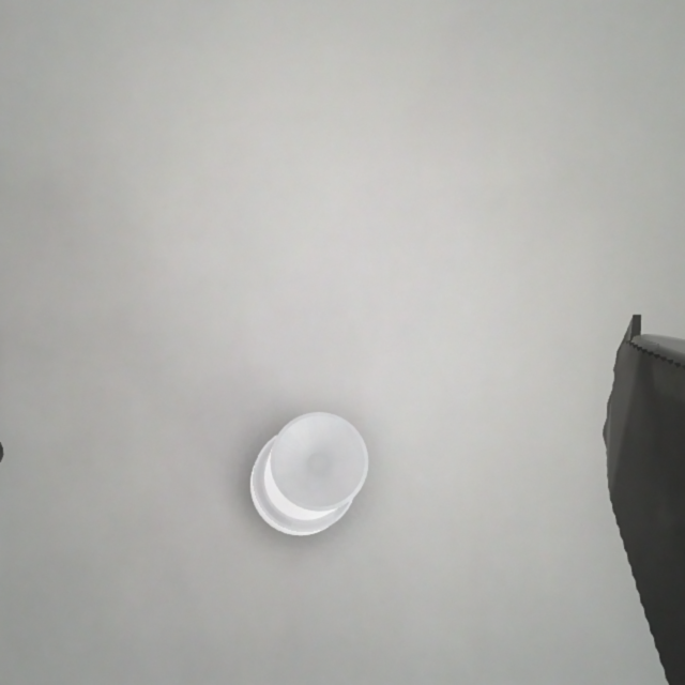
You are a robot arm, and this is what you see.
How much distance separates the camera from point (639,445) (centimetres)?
Point (639,445) sits about 6.9 cm away.

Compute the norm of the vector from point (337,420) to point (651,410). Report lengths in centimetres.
Best guess: 6.0 cm.

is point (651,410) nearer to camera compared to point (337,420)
yes

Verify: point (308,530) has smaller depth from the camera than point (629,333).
no

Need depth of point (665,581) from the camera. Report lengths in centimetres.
The depth is 6.4 cm.

